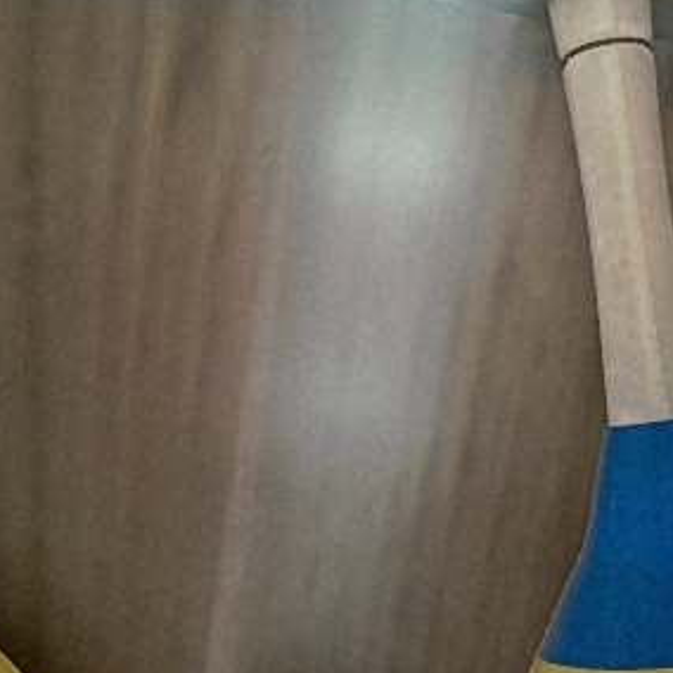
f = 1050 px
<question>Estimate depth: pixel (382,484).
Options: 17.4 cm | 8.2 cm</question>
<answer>17.4 cm</answer>
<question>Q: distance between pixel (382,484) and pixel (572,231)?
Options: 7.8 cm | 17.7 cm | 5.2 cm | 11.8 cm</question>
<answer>5.2 cm</answer>
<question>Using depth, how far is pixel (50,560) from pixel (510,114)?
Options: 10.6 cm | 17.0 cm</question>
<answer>10.6 cm</answer>
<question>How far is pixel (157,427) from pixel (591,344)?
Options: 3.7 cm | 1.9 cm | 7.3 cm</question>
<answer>7.3 cm</answer>
